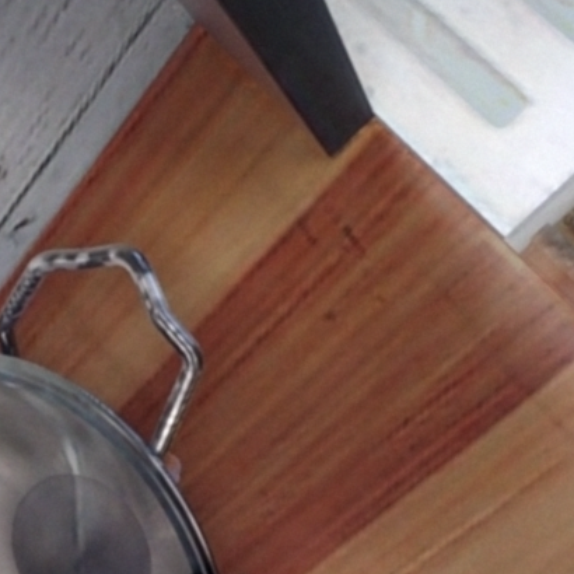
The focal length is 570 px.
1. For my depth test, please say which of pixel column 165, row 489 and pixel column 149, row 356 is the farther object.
Pixel column 149, row 356, it's more distant.
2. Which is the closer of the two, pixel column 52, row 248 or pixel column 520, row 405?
The nearer one is pixel column 520, row 405.
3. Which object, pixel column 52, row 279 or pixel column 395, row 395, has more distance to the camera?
I'd go with pixel column 52, row 279.
